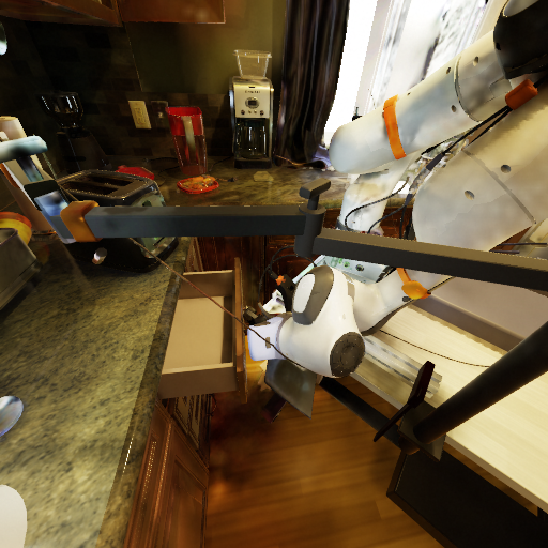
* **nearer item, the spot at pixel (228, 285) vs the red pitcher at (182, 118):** The spot at pixel (228, 285)
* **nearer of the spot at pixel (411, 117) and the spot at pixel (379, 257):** The spot at pixel (379, 257)
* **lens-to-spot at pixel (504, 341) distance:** 56.8 cm
